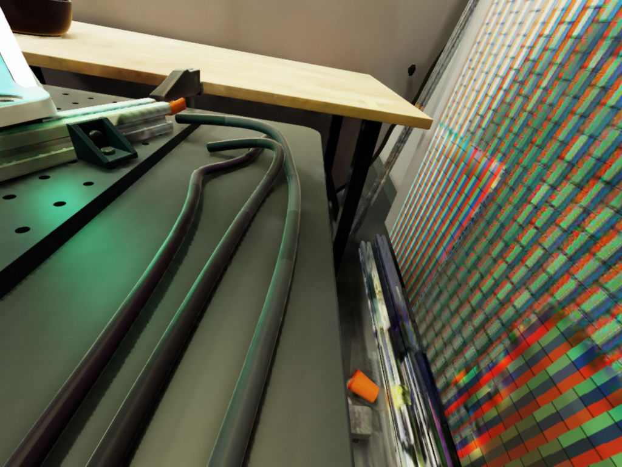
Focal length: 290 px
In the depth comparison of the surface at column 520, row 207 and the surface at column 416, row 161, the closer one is the surface at column 520, row 207.
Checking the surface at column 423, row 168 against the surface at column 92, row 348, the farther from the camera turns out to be the surface at column 423, row 168.
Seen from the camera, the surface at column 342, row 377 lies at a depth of 11.3 centimetres.
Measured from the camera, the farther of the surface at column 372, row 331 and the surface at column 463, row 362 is the surface at column 372, row 331.
